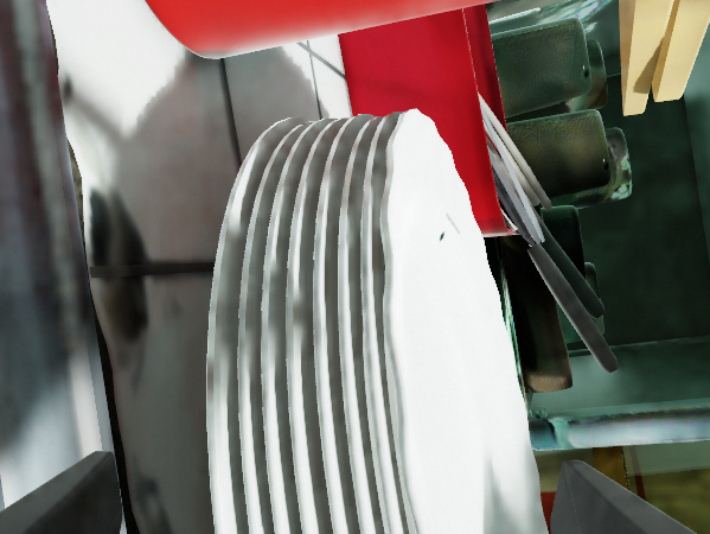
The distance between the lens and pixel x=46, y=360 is 5.7 inches.
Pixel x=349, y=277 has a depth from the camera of 6.4 inches.
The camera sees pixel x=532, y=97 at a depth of 23.3 inches.
